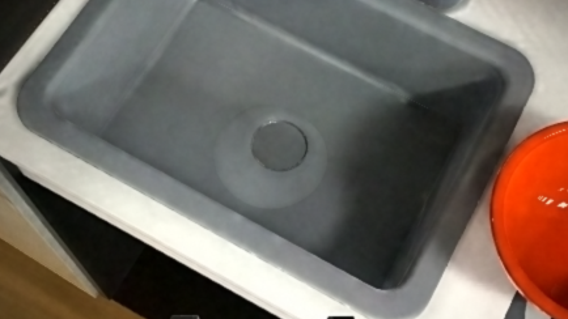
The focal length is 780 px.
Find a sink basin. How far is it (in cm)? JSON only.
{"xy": [169, 97], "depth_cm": 51.6}
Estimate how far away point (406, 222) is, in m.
0.493
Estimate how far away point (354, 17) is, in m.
0.485
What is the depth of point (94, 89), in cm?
47.5
